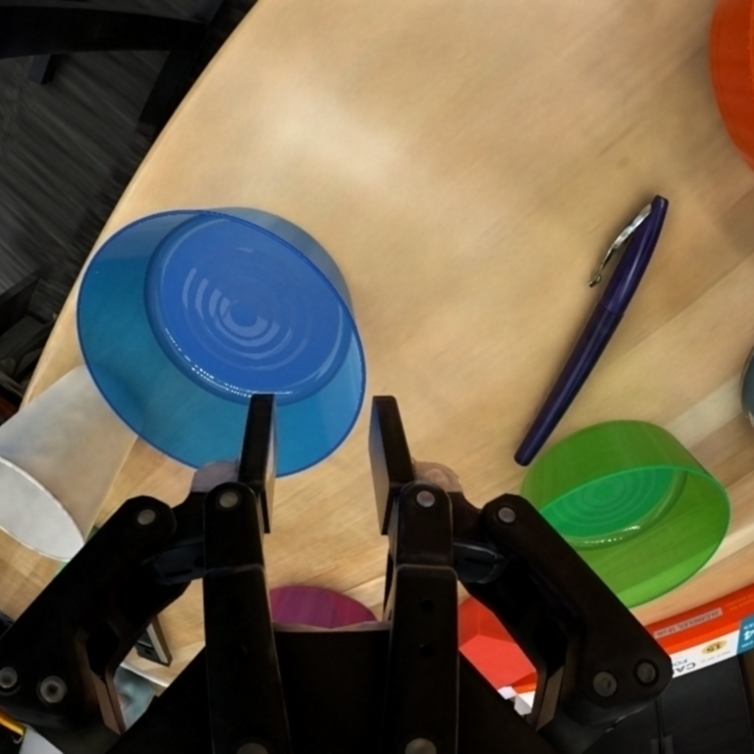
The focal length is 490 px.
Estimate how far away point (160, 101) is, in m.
1.010
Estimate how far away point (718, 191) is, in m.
0.137
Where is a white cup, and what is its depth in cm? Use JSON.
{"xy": [80, 462], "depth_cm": 21.1}
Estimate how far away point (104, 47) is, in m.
0.641
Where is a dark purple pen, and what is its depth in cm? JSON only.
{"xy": [562, 393], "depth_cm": 19.4}
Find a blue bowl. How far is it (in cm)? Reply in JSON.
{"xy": [188, 369], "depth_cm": 24.1}
